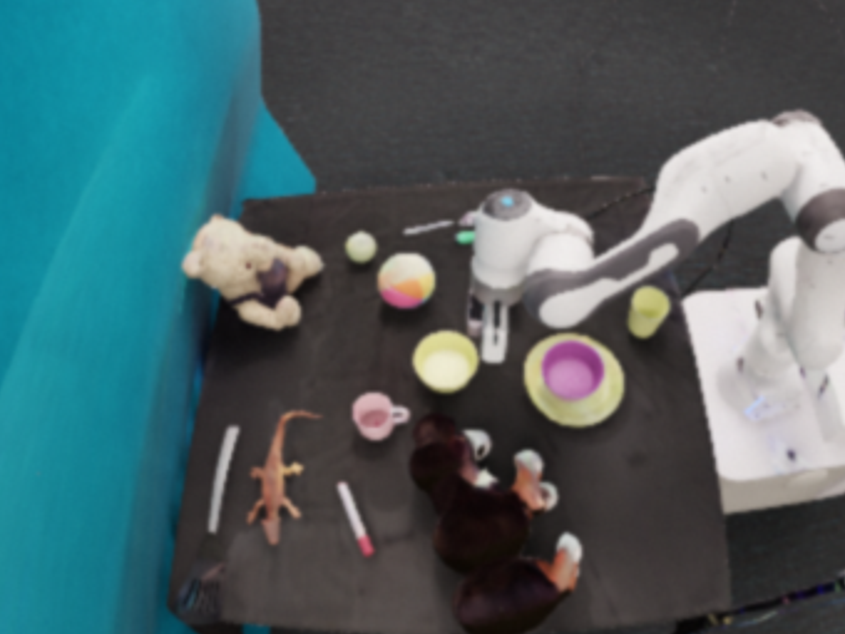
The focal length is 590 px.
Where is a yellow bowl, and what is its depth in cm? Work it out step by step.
Pixel: (456, 359)
Opposite edges: (425, 381), (468, 338)
Apparent size = sqrt((468 - 425)^2 + (381 - 338)^2) = 61 px
Physical size ≈ 11.5 cm
Depth = focal length * physical size / apparent size = 590 * 11.5 / 61 = 111.2 cm
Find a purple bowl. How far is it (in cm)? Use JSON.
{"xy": [565, 381], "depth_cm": 105.8}
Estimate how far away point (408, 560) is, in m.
0.930
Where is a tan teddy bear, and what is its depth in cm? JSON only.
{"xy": [269, 282], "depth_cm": 115.8}
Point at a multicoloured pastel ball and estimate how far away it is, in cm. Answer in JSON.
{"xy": [408, 284], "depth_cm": 113.4}
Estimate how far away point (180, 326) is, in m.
1.068
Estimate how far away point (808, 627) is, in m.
1.111
